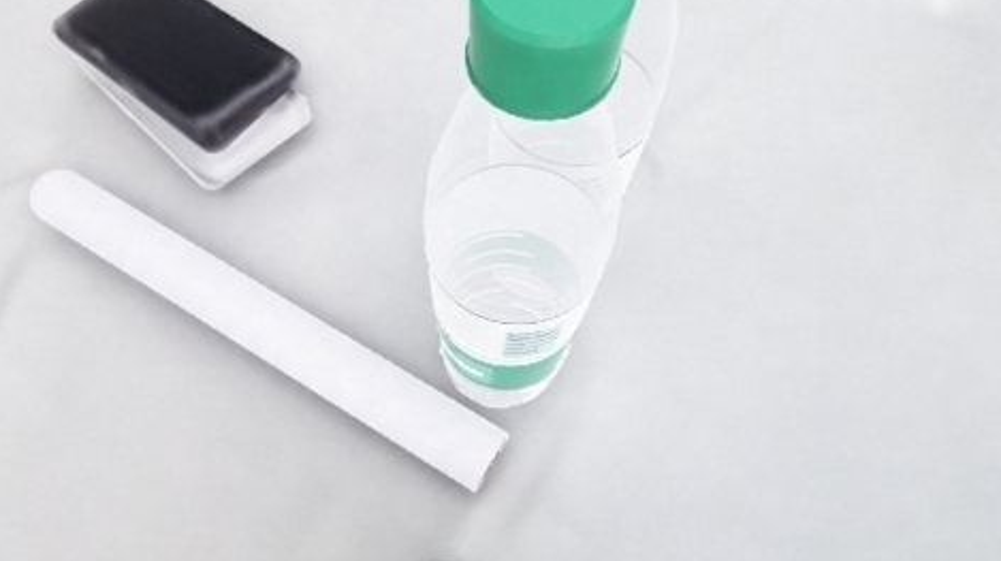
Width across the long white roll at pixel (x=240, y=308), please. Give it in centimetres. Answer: 3.3 centimeters
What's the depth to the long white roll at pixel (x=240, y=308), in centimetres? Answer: 29.1 centimeters
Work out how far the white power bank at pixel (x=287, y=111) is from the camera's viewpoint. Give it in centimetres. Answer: 35.1 centimeters
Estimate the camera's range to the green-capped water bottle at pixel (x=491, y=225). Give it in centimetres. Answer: 14.8 centimeters
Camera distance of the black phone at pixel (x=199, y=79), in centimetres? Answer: 34.4 centimeters
